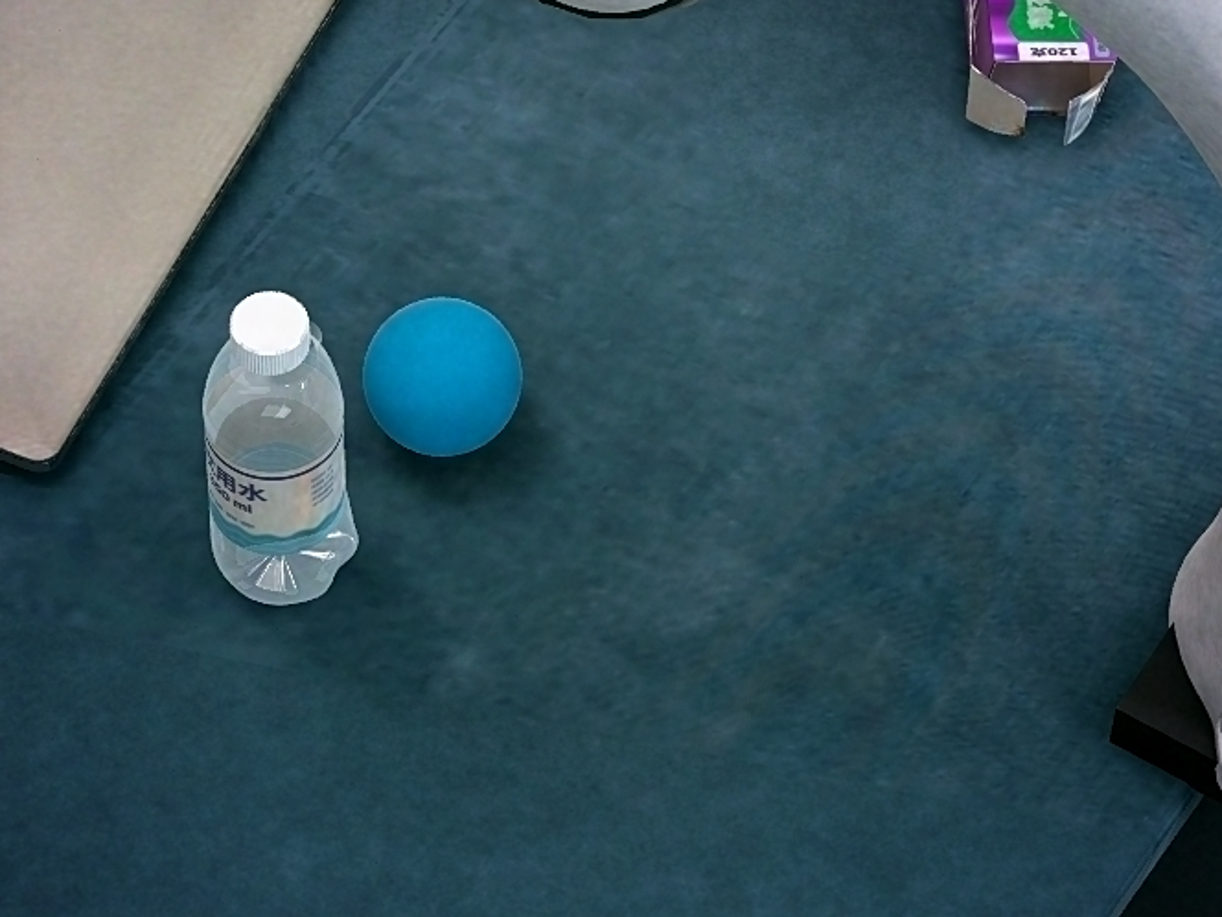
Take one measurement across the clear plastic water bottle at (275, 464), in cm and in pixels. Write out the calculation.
Real size: about 5.4 cm
Edge pixels: (208, 472), (344, 457)
Apparent size = sqrt((344 - 208)^2 + (472 - 457)^2) = 137 px
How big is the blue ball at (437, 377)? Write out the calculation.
Real size: about 6.5 cm
Edge pixels: (363, 377), (522, 377)
Apparent size = 522 - 363 = 159 px
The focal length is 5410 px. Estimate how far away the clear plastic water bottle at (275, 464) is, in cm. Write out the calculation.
Depth = focal length * real size / apparent size = 5410 * 5.4 / 137 = 213.2 cm
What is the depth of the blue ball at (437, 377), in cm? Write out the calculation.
Depth = focal length * real size / apparent size = 5410 * 6.5 / 159 = 221.2 cm
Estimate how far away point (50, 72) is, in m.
2.31
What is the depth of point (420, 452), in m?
2.20
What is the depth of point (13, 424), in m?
2.21
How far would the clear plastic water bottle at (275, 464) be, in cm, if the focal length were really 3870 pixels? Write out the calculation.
Depth = focal length * real size / apparent size = 3870 * 5.4 / 137 = 152.5 cm
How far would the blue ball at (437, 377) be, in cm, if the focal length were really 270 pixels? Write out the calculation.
Depth = focal length * real size / apparent size = 270 * 6.5 / 159 = 11.0 cm
